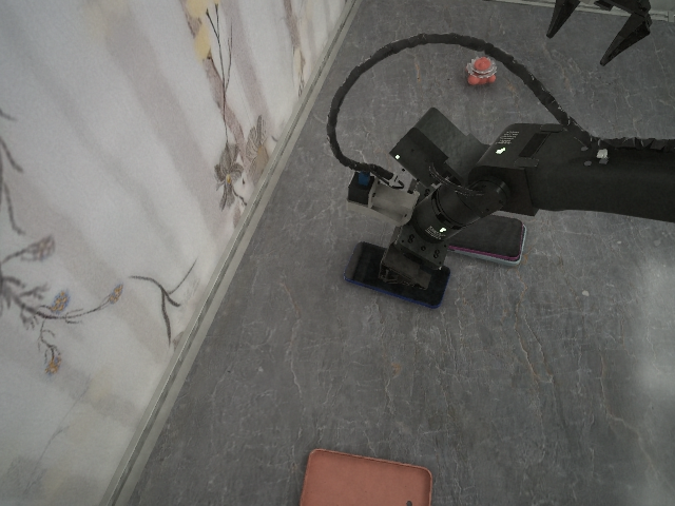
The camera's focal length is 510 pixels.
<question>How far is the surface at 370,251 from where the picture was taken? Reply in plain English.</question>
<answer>Estimated at 767 millimeters.</answer>
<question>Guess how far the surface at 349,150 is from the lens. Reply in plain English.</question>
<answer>The depth is 884 millimeters.</answer>
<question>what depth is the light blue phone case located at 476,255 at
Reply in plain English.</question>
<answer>That's 751 millimeters.</answer>
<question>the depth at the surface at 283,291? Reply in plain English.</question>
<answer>Depth: 751 millimeters.</answer>
